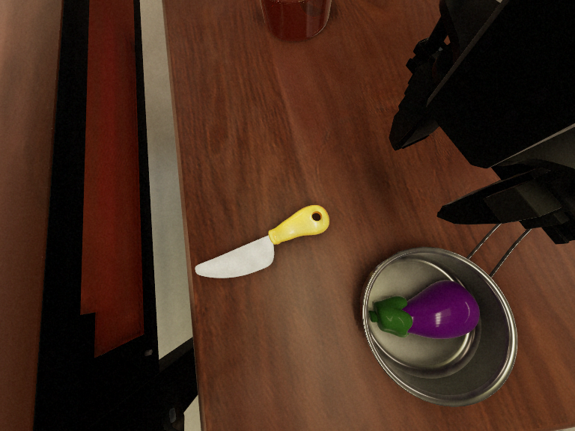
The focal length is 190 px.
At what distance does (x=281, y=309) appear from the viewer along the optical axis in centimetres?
16.6

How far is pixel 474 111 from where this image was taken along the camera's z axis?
0.051m

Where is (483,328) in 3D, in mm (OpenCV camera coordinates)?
(145, 84, 145)

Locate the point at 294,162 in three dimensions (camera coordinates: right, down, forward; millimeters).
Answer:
(7, -53, 197)

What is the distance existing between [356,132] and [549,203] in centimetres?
15.8

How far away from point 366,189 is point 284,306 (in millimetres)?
130

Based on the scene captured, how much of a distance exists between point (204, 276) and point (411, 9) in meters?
0.379

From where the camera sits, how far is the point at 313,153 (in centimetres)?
19.8

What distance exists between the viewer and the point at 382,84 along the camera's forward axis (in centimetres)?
21.1

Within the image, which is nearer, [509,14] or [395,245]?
[509,14]

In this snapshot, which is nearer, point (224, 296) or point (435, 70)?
point (435, 70)

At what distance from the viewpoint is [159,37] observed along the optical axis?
1.228 metres

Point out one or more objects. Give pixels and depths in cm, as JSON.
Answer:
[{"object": "silver pot", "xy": [429, 378], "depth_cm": 14.2}, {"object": "knife", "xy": [252, 256], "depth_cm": 17.3}, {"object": "purple toy eggplant", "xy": [398, 314], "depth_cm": 14.3}]

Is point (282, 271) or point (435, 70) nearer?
point (435, 70)

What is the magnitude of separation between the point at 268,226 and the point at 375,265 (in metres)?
0.101

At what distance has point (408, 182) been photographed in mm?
184

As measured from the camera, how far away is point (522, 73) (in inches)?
1.57

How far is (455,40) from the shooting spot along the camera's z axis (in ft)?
0.219
